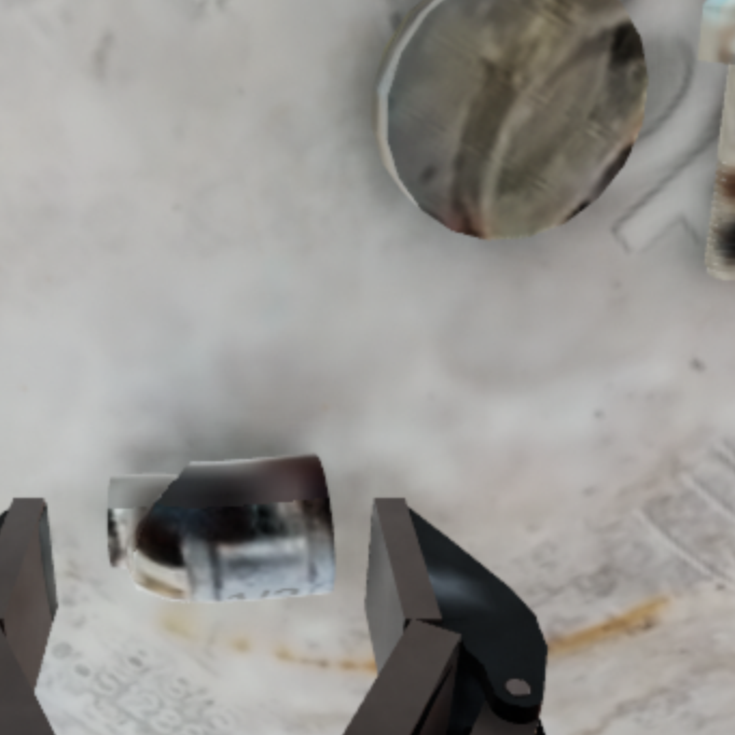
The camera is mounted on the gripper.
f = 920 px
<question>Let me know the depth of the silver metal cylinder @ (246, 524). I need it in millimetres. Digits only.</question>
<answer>178</answer>
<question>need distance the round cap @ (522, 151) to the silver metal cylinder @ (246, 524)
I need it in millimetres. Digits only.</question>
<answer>84</answer>
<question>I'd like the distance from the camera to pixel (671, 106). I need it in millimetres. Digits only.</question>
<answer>181</answer>
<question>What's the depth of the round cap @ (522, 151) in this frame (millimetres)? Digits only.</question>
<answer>162</answer>
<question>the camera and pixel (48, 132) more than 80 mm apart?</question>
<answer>Yes.</answer>
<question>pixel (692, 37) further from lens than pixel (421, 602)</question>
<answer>Yes.</answer>
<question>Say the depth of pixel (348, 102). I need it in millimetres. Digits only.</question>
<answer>172</answer>
